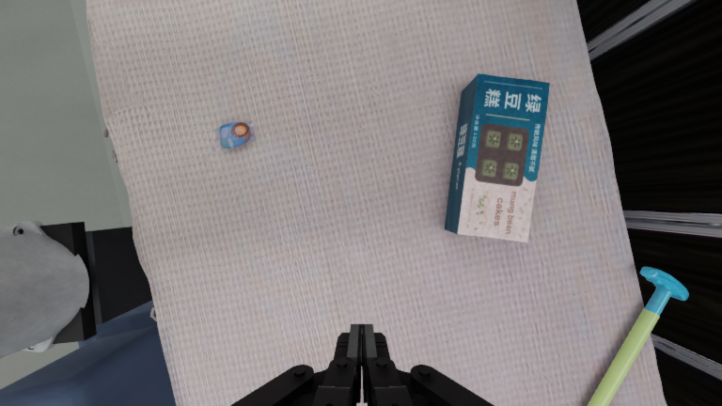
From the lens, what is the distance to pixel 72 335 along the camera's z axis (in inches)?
14.68

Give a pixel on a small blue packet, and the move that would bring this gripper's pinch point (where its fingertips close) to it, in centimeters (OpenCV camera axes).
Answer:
(242,136), offset (-17.3, -18.1, 22.2)

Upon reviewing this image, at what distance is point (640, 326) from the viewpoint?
0.37m

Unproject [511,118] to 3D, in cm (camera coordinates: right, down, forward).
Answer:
(19.5, -10.9, 33.6)

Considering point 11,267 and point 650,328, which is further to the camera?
point 650,328

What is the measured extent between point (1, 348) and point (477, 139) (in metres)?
0.64

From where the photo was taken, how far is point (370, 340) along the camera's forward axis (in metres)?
0.14

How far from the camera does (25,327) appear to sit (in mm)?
323

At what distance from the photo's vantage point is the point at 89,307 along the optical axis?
1.263ft

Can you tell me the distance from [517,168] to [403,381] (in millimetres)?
313

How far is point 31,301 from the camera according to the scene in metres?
0.32

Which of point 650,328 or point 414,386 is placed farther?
point 650,328

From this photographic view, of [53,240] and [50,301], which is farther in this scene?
[53,240]

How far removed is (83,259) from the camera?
1.256ft

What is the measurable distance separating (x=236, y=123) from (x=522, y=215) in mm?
413

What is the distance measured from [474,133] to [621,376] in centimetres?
40.4

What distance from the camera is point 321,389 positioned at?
0.10 meters

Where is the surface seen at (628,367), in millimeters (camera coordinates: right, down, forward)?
(379, 234, 369)
